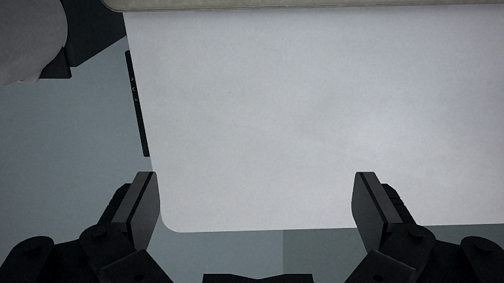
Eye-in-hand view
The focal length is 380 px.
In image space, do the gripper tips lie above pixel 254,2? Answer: No
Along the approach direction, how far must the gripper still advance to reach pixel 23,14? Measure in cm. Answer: 33
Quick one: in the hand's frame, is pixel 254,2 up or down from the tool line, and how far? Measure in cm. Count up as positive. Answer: 5
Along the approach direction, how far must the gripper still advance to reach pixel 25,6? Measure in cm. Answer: 34
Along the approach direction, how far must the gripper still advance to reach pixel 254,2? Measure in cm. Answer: 30
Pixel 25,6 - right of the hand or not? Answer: No
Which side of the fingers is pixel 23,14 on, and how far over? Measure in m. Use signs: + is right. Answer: -0.28
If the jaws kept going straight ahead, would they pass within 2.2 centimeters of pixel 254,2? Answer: No
